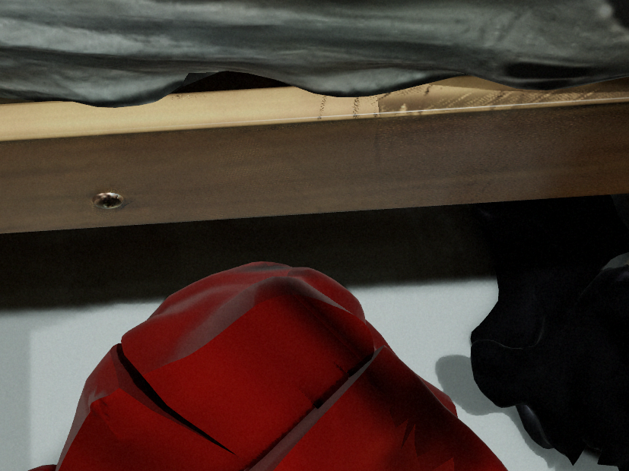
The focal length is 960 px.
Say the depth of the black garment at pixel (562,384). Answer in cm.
70.9 cm

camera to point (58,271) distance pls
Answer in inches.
31.6 in

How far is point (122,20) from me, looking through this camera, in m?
0.366 m

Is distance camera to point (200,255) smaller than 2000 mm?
Yes

